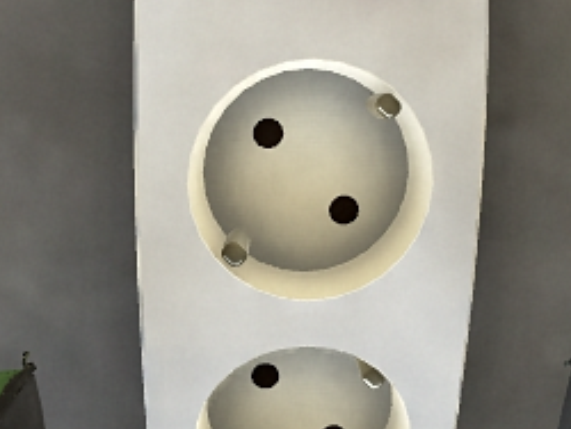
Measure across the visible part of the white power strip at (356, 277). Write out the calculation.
Real size ≈ 5.2 cm
Endpoints: (137, 277), (475, 277)
Apparent size = 475 - 137 = 338 px
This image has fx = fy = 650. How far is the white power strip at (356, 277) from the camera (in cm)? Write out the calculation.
Distance from the camera = focal length × real size / apparent size = 650 × 5.2 / 338 = 10.0 cm
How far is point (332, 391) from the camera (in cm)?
11.9
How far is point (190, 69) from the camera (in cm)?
9.0
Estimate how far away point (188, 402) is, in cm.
10.3
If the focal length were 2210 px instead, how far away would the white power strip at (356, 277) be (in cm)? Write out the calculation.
Distance from the camera = focal length × real size / apparent size = 2210 × 5.2 / 338 = 34.0 cm
